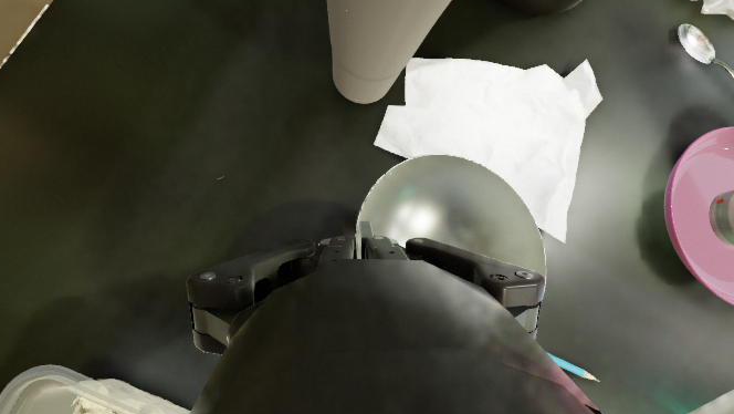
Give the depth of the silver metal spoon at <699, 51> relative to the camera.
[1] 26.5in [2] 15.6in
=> 2
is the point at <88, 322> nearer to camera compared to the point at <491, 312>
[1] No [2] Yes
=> 1
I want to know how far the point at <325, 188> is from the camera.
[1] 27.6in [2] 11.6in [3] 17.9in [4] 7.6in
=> 2
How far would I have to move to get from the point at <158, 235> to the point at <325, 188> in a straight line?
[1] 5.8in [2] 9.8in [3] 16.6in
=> 1
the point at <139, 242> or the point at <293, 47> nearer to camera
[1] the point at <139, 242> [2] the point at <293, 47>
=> 1
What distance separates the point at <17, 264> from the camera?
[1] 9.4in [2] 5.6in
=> 1
